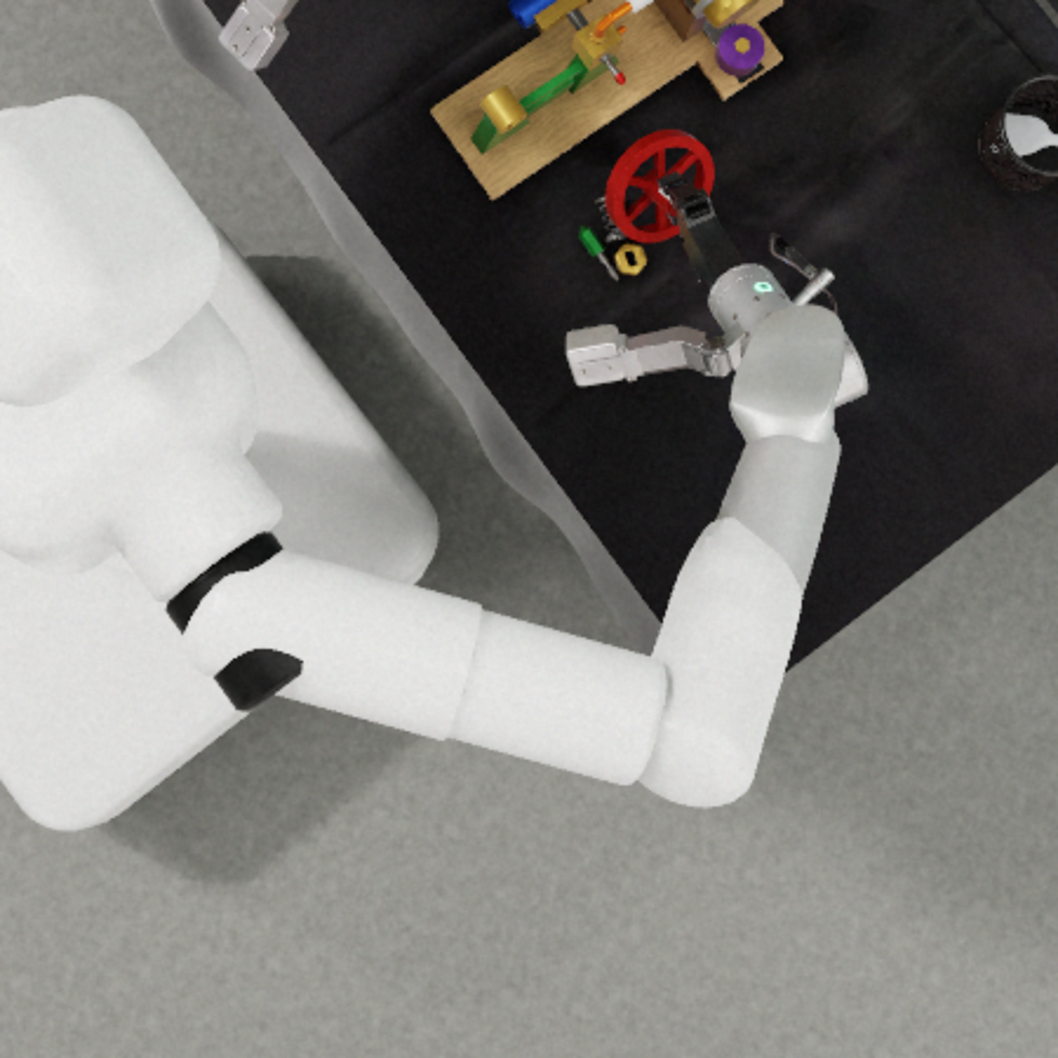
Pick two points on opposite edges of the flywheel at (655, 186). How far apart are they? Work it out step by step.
Physical span ≈ 10.1 cm
Edge pixels: (618, 230), (697, 138)
Apparent span = √((697 - 618)² + (230 - 138)²) = 121 px
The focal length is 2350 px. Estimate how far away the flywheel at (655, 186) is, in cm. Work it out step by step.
Distance = focal length × physical span / apparent span = 2350 × 10.1 / 121 = 196.2 cm
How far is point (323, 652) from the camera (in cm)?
146.9
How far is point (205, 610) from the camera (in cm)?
146.8
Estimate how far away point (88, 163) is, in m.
1.313
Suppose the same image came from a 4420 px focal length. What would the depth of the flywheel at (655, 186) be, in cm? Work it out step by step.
Distance = focal length × physical span / apparent span = 4420 × 10.1 / 121 = 368.9 cm
